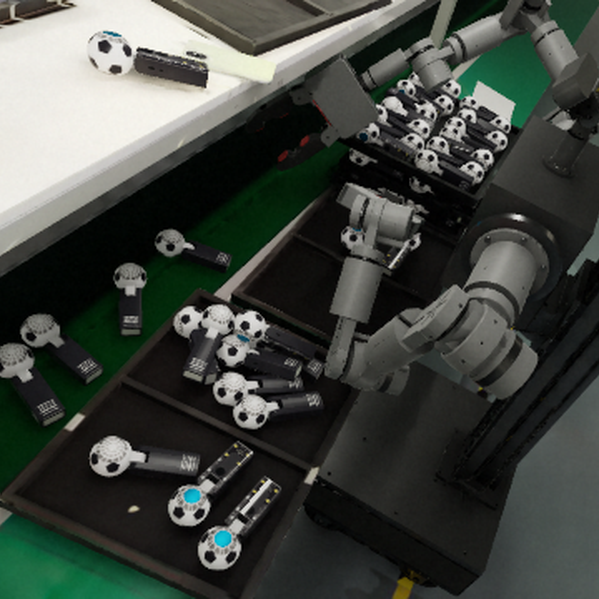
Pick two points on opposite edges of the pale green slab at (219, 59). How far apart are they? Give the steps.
Actual span: about 15.9 cm
Opposite edges: (183, 49), (274, 74)
Span in the image = sqrt((274 - 183)^2 + (74 - 49)^2) = 94 px
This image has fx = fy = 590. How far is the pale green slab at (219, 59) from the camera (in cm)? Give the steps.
Distance from the camera = focal length * actual span / span in the image = 590 * 15.9 / 94 = 99.8 cm
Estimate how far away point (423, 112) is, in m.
1.833
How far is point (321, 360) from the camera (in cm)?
130.3
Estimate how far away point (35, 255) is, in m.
1.298
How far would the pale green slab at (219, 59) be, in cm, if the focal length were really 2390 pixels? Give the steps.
Distance from the camera = focal length * actual span / span in the image = 2390 * 15.9 / 94 = 404.3 cm
